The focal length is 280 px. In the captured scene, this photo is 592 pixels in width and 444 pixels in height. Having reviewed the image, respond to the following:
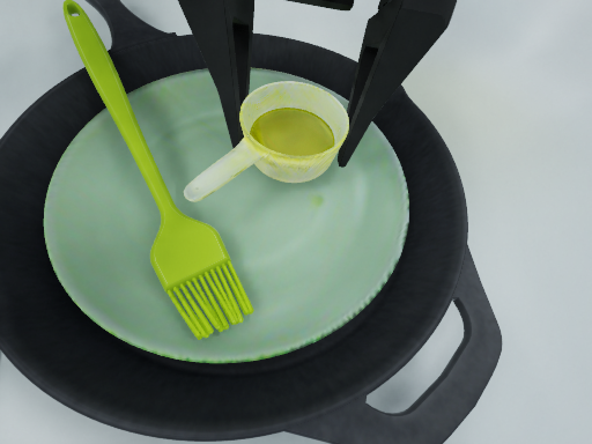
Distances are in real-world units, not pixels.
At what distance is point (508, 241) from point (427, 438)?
0.132 metres

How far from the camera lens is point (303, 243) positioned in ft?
0.469

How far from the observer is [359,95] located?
15.2 cm

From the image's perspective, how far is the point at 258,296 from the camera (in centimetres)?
12.7

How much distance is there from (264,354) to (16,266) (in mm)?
104

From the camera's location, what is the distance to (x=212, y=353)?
0.105 m

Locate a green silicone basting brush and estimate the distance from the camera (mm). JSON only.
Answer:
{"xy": [185, 263], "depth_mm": 120}

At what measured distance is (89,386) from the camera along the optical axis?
0.289 feet

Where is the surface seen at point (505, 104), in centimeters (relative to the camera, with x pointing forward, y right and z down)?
(23.3, 17.7, -9.9)

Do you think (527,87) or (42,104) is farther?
(527,87)

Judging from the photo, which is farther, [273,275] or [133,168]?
[133,168]

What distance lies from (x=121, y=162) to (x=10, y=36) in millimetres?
175

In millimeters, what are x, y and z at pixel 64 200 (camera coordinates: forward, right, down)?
(131, -110, -10)

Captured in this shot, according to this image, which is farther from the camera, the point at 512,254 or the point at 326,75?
the point at 326,75

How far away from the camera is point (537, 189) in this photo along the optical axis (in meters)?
0.189

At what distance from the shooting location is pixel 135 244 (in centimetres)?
13.4

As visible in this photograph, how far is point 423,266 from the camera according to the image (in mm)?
131

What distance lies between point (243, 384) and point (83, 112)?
0.165 metres
